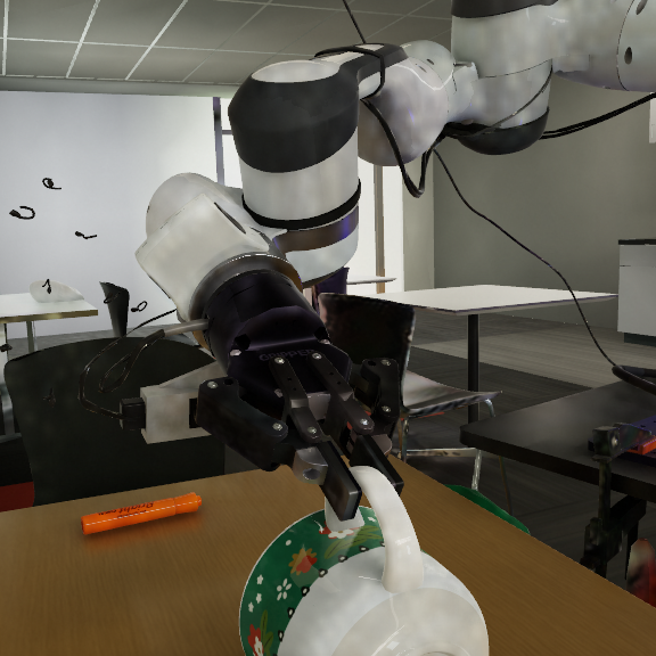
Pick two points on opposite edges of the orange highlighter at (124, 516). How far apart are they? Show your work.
True span ~ 9.5 cm
Endpoints: (81, 526), (175, 505)
Apparent span = sqrt((175 - 81)**2 + (526 - 505)**2) = 96 px
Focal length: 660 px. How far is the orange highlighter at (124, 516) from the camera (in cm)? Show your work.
Distance = focal length * true span / apparent span = 660 * 9.5 / 96 = 65.3 cm
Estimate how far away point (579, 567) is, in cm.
54.5
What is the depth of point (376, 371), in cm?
40.7
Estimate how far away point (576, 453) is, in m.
0.675
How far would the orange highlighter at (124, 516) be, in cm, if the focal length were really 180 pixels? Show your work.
Distance = focal length * true span / apparent span = 180 * 9.5 / 96 = 17.8 cm
